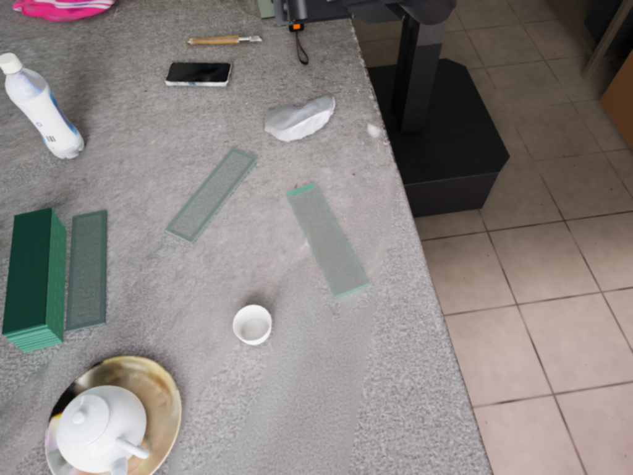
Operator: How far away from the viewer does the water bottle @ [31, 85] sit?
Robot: 788 mm
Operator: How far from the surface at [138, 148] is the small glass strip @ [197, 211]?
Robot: 221 mm
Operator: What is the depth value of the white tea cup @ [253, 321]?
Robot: 730 mm
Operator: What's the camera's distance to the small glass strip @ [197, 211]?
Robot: 849 mm
